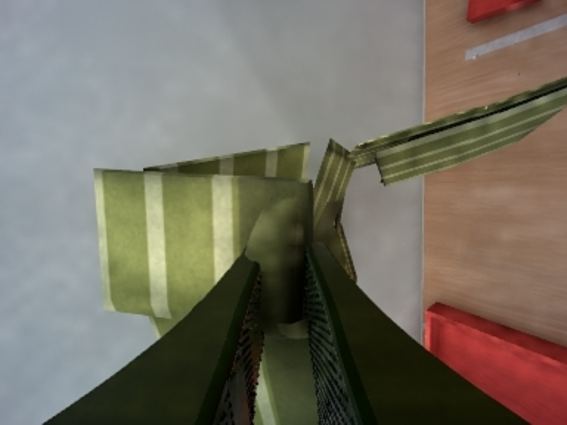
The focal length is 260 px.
Tell me how far into the scene the surface at column 45, row 19 sits, measured from the camera.
approximately 0.159 metres
the surface at column 476, row 344 further than 0.62 metres from cam
True or false?
false
Taking depth into account, what's the distance between the surface at column 260, row 251 and the surface at column 476, row 344?
approximately 0.509 metres
Please give distance of the surface at column 45, row 19 from the surface at column 138, row 174.
approximately 0.150 metres
The surface at column 428, row 207 is how far from the camera?
approximately 0.441 metres
